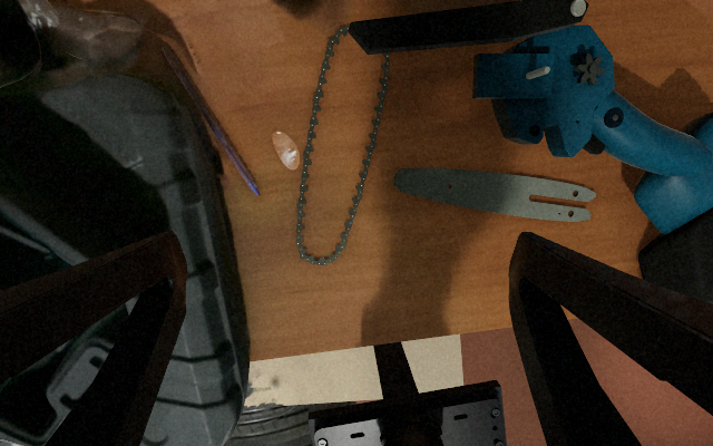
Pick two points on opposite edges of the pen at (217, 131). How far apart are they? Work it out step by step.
True size ≈ 15.2 cm
Opposite edges: (163, 45), (259, 196)
Size in the image = √((259 − 163)² + (196 − 45)²) = 179 px
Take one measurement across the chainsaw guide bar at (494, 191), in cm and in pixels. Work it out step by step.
True size ≈ 3.7 cm
Opposite edges: (492, 211), (496, 173)
Size in the image = √((496 − 492)² + (211 − 173)²) = 38 px
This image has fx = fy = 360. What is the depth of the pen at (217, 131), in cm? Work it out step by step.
Depth = focal length × true size ÷ size in the image = 360 × 15.2 ÷ 179 = 30.6 cm
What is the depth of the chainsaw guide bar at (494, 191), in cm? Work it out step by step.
Depth = focal length × true size ÷ size in the image = 360 × 3.7 ÷ 38 = 35.1 cm
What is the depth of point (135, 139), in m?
0.261
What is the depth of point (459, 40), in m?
0.226
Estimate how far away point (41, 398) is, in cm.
25.7
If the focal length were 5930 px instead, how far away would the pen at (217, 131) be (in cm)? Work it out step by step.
Depth = focal length × true size ÷ size in the image = 5930 × 15.2 ÷ 179 = 503.6 cm
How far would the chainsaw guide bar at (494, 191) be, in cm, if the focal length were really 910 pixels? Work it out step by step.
Depth = focal length × true size ÷ size in the image = 910 × 3.7 ÷ 38 = 88.6 cm
